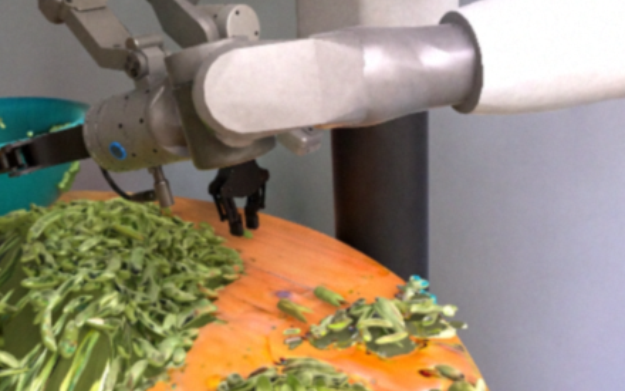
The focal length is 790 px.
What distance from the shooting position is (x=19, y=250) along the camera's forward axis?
2.816 ft

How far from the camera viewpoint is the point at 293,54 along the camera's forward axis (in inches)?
18.69

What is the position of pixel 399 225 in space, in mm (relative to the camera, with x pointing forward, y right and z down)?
(1016, 113, 38)

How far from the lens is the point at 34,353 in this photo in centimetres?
69.6

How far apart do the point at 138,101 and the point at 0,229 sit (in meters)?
0.459

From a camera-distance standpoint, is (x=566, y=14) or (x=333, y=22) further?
(x=333, y=22)

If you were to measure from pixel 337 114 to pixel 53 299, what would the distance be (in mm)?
369

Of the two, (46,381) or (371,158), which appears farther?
(371,158)

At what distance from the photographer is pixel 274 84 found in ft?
1.542

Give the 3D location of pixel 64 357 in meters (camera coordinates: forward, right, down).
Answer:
(0.673, -0.212, 0.138)

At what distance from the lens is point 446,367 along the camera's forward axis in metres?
0.699

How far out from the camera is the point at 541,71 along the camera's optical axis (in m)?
0.538

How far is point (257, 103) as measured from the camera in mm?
468

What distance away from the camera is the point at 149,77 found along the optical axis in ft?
1.762

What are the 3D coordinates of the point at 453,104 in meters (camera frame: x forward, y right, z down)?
(0.567, 0.102, -0.065)

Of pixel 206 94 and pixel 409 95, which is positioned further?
pixel 409 95

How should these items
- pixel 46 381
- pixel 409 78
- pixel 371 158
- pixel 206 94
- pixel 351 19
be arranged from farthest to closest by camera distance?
pixel 371 158, pixel 351 19, pixel 46 381, pixel 409 78, pixel 206 94

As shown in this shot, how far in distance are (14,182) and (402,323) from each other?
599mm

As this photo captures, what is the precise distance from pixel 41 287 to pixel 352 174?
41.8 cm

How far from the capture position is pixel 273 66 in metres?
0.469

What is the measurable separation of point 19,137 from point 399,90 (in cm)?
99.5

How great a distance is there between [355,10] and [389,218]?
0.268 meters

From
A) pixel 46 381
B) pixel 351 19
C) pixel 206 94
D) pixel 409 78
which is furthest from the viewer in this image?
pixel 351 19
